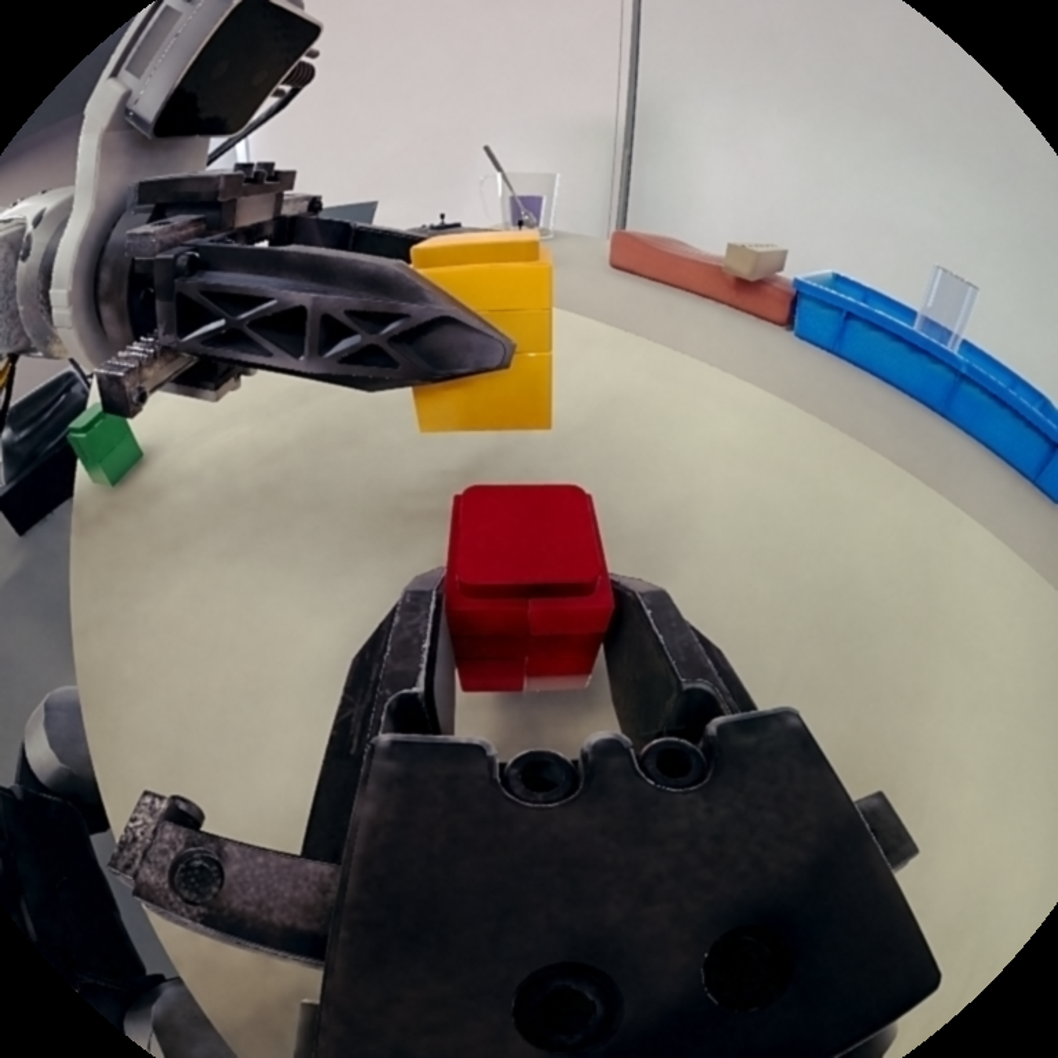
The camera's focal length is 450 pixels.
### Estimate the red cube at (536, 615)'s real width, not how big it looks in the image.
approximately 32 mm

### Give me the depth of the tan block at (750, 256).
approximately 330 mm

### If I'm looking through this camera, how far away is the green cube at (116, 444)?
approximately 182 mm

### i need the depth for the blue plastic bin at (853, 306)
approximately 287 mm

